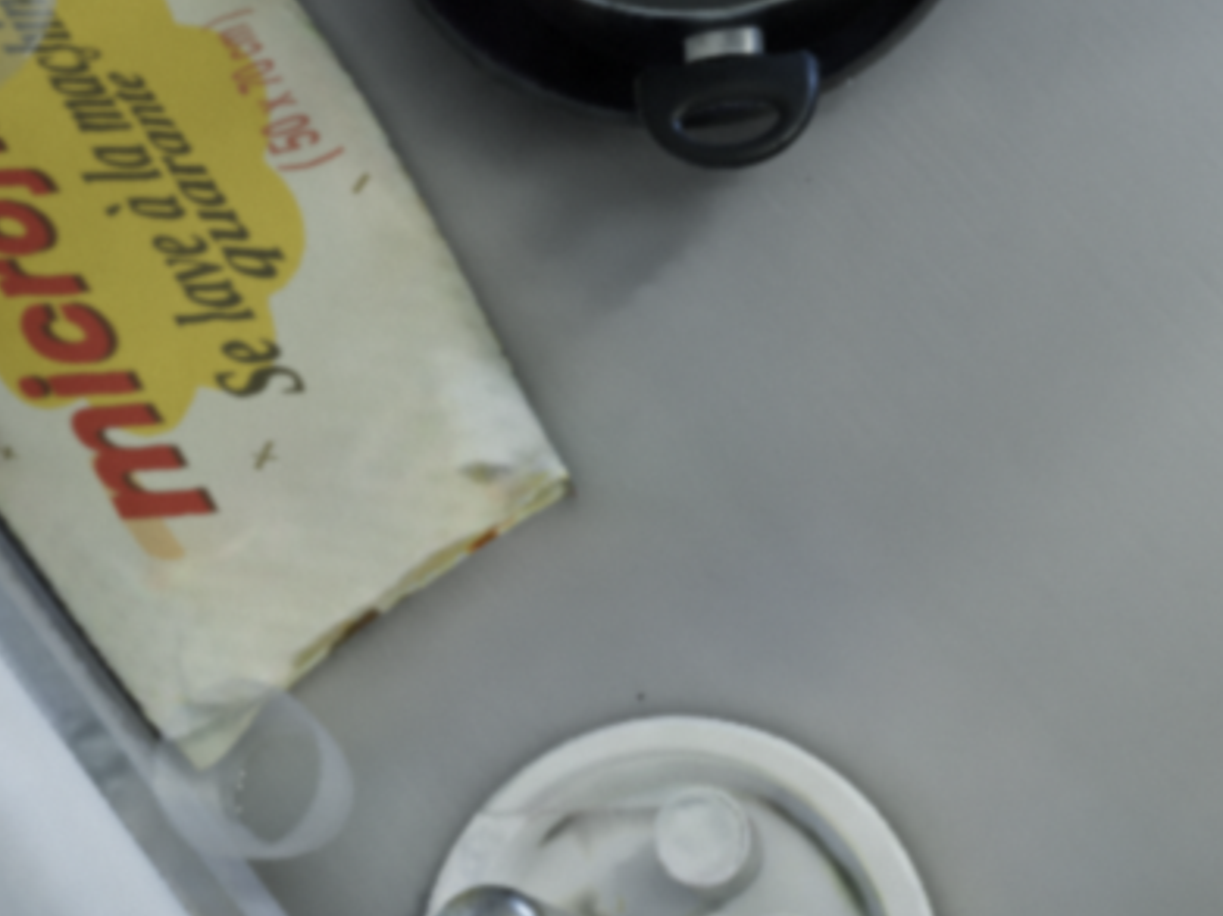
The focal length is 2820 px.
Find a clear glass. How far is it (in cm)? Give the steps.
Location: (267, 786)
Opposite edges: (253, 679), (253, 859)
Size in pixels = 859 - 679 = 180 px
True size: about 7.6 cm
Distance = focal length * true size / size in pixels = 2820 * 7.6 / 180 = 119.1 cm
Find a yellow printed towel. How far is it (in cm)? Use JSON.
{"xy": [120, 357], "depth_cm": 137.6}
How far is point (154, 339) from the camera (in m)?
1.376
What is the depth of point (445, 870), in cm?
126.8
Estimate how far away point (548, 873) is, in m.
1.278
